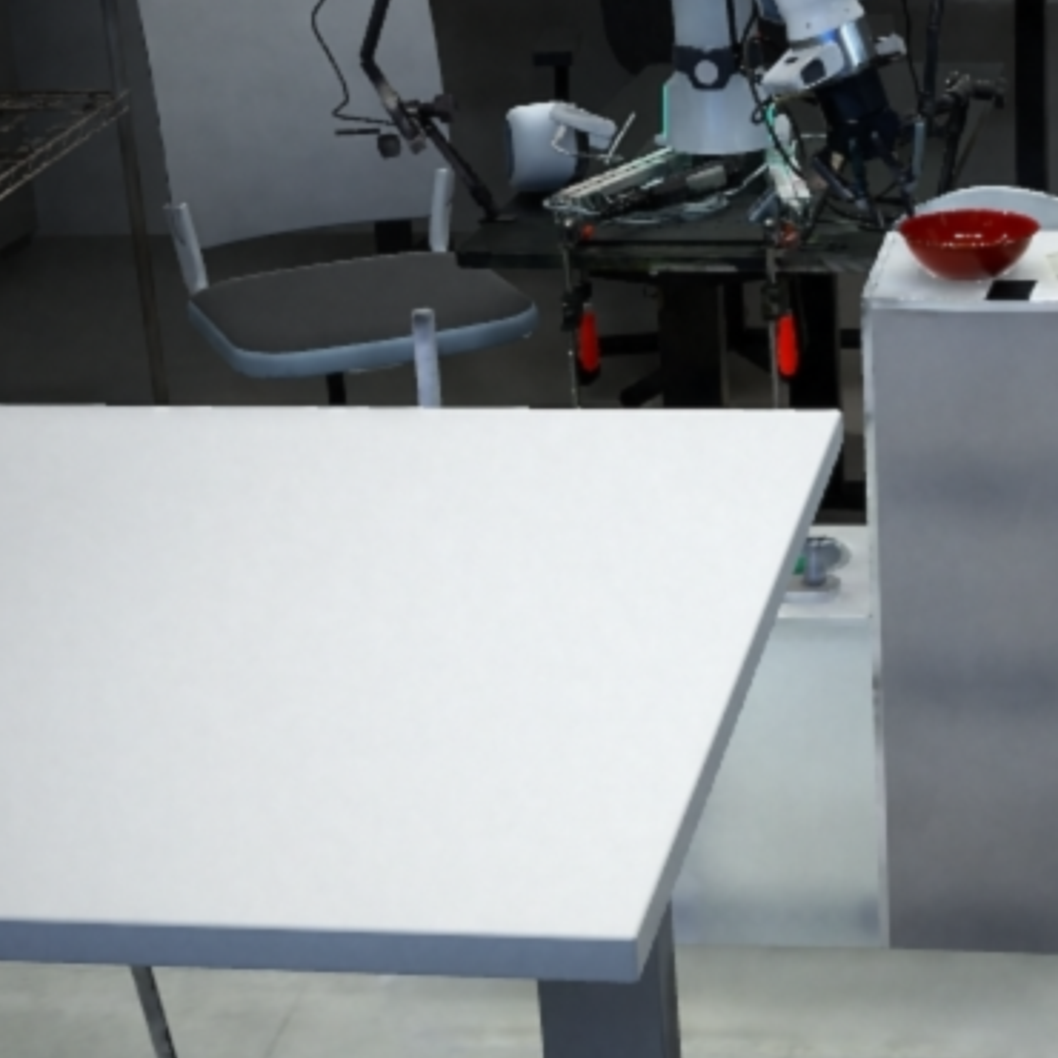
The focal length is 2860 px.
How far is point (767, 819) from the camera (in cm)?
339.9
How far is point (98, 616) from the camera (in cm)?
167.7
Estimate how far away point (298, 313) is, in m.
4.249
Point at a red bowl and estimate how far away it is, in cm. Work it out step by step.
Position in the image: (962, 238)
Opposite edges: (907, 244), (1028, 244)
Size in the image = 1028 - 907 = 121 px
Real size ≈ 13.4 cm
Distance from the camera = focal length × real size / size in the image = 2860 × 13.4 / 121 = 316.7 cm
